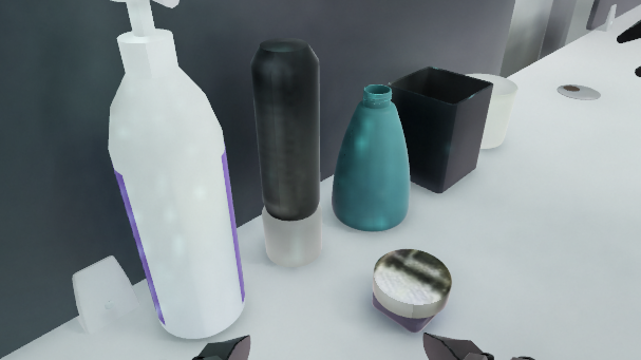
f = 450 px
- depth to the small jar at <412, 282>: 352mm
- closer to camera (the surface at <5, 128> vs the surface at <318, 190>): the surface at <5, 128>
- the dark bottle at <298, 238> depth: 400mm
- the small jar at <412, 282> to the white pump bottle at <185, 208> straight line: 181mm
